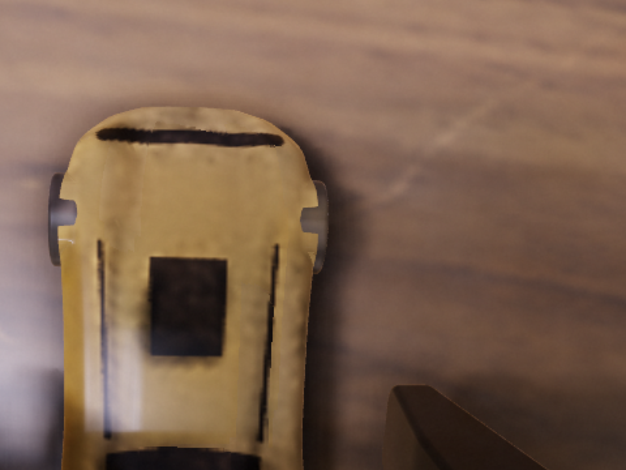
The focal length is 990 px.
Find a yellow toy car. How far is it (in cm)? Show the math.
Location: (196, 414)
Endpoints: (64, 418), (302, 424)
Size in pixels = √((302 - 64)² + (424 - 418)²) = 238 px
Physical size ≈ 2.7 cm
Depth = focal length · physical size / size in pixels = 990 · 2.7 / 238 = 11.2 cm
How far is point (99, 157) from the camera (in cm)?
11.1
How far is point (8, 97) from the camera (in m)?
0.121
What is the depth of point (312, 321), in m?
0.123
